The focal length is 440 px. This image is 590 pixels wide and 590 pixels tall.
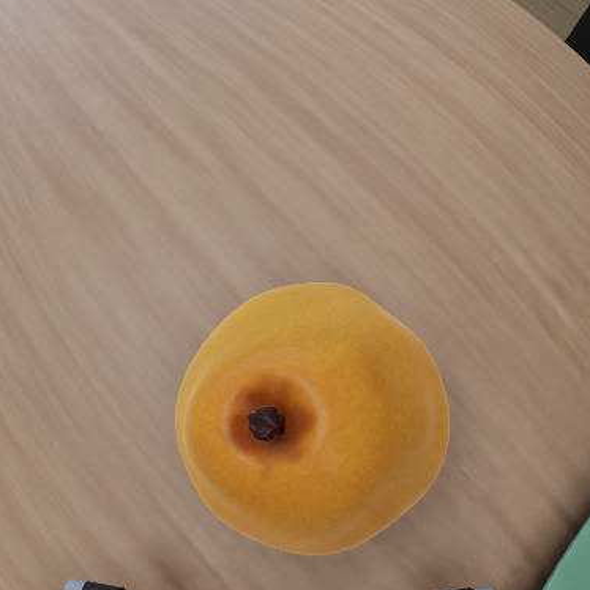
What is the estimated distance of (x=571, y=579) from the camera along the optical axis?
113mm

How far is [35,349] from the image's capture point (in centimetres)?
14.7

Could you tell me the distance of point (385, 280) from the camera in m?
0.16

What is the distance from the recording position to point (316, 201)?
0.16 meters

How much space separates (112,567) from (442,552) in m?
0.12

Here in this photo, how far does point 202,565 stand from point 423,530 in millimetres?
79

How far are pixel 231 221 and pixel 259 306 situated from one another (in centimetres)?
7.7

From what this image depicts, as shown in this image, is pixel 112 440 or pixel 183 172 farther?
pixel 183 172

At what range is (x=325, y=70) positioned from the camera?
18.2 centimetres

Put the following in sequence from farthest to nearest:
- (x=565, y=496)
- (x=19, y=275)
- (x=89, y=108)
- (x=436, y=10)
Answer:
(x=436, y=10) > (x=89, y=108) > (x=19, y=275) > (x=565, y=496)

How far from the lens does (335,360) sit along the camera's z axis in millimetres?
69

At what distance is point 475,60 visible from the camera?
0.616 ft

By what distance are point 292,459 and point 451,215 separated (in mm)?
130

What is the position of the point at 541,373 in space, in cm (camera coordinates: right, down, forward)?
(9.5, 2.9, 14.7)

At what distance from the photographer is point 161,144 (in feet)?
0.56

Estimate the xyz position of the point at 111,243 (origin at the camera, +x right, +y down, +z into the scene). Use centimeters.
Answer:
(-7.1, -2.1, 15.9)

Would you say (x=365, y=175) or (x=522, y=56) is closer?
(x=365, y=175)

